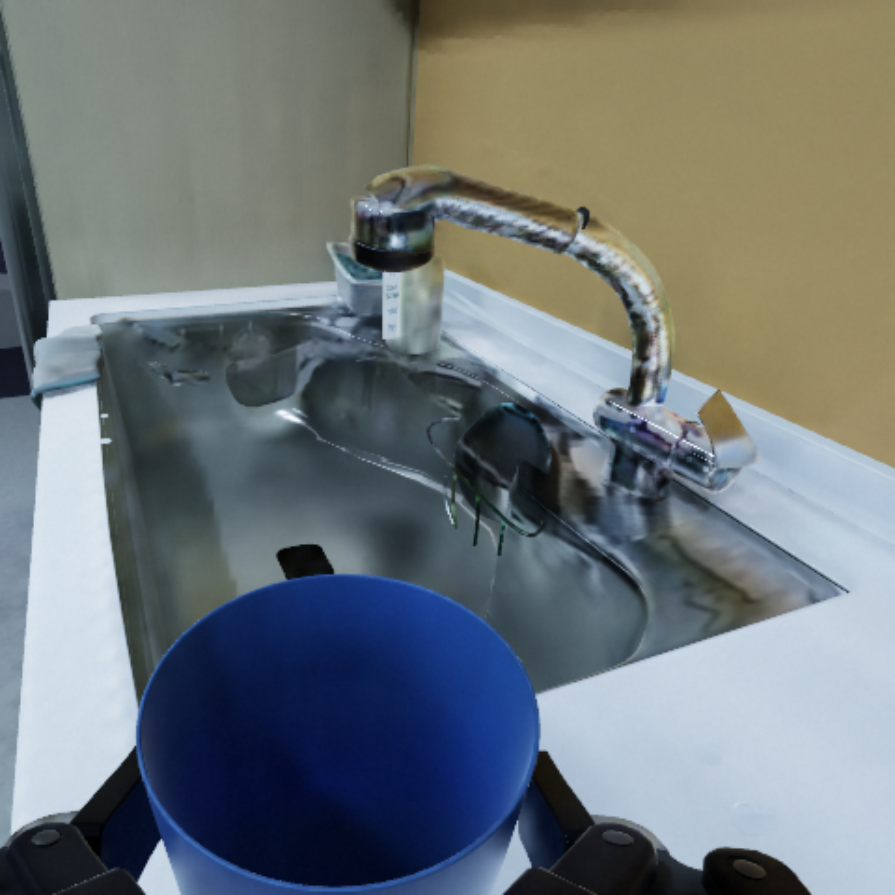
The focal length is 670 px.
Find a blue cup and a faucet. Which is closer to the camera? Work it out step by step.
Blue cup: pixel (385, 705), depth ≈ 20.2 cm
Faucet: pixel (386, 215), depth ≈ 44.4 cm
Depths: 20.2 < 44.4
Closer: blue cup
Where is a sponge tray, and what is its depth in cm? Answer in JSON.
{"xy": [353, 291], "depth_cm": 108.5}
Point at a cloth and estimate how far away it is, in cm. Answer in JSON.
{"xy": [51, 370], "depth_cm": 75.8}
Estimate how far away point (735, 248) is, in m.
0.623
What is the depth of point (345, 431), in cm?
106.9
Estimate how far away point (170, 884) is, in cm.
27.6
